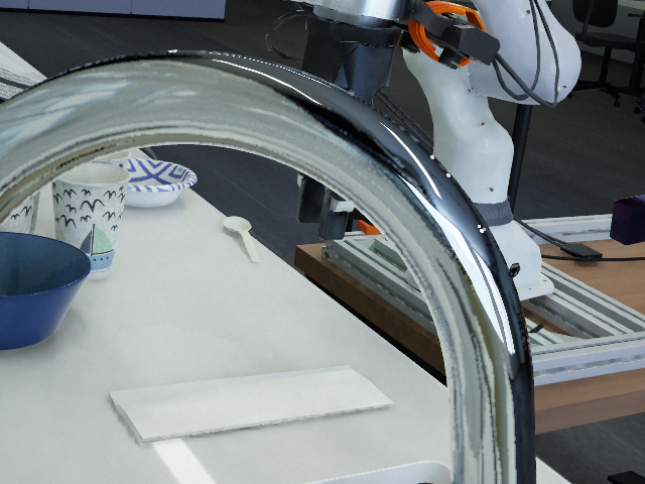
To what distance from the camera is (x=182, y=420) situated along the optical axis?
0.882m

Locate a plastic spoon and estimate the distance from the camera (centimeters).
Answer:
(230, 225), 139.9 centimeters

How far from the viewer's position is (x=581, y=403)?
4.316ft

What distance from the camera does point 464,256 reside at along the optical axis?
0.321 meters

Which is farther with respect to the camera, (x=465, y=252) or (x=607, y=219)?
(x=607, y=219)

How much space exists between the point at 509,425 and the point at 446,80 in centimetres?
113.7

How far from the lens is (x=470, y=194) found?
1452 millimetres

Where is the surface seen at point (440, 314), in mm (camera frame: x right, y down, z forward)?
(37, 22, 332)

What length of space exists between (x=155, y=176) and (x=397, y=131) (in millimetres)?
1240

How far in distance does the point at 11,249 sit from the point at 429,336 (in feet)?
1.994

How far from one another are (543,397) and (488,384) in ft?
3.328

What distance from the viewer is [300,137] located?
31.2 centimetres

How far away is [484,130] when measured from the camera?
1446mm

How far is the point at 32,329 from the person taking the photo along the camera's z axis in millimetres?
977

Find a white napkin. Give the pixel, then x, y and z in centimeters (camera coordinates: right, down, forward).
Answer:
(143, 416), at (-14.7, 14.4, 88.0)

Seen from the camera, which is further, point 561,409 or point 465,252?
point 561,409

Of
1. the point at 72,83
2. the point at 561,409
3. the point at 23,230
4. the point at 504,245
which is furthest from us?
the point at 504,245

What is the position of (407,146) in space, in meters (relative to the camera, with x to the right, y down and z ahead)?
(0.025, -0.028, 0.318)

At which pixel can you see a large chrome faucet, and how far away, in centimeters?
(288,113), 31.0 centimeters

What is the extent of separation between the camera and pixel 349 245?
66.14 inches
